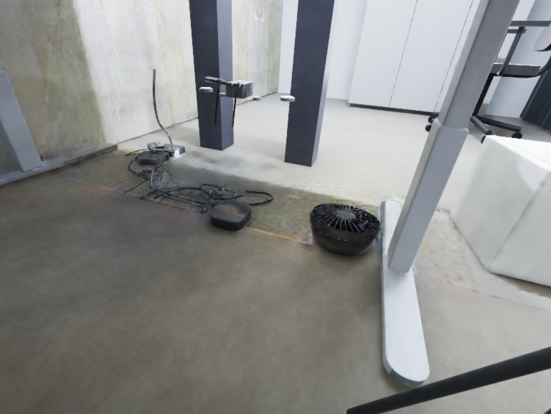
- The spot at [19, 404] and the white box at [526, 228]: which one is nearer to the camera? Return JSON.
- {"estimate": "spot at [19, 404]"}
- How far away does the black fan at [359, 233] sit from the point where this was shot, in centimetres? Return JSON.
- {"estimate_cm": 72.4}
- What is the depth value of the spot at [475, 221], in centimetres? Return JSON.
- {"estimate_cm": 85.0}
